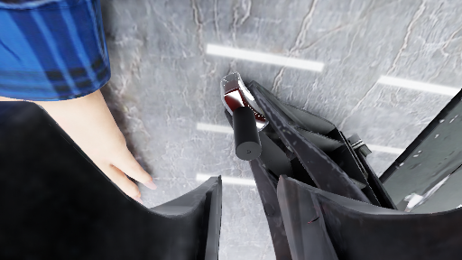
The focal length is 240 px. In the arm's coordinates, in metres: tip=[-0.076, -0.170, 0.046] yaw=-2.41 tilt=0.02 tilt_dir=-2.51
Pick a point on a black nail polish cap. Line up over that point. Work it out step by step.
Black nail polish cap: pixel (244, 148)
Spot straight below the gripper: (248, 152)
Offset right in the picture ≈ -0.002 m
Offset up in the picture ≈ 0.003 m
Picture right, in the arm's axes = (cos(yaw), sin(yaw)) = (cos(-2.41), sin(-2.41)) = (-0.744, -0.668)
Picture up, in the arm's axes = (-sin(yaw), cos(yaw)) = (0.668, -0.744)
Move = offset right × picture right + offset up × picture up = -0.002 × (-0.744, -0.668) + 0.003 × (0.668, -0.744) = (0.003, -0.001) m
Goal = tip + move = (-0.076, -0.170) + (0.003, -0.001) = (-0.073, -0.171) m
Distance to move = √(0.003² + (-0.001)²) = 0.003 m
Lined up to begin with (within 0.02 m)? 0.003 < 0.02, so yes
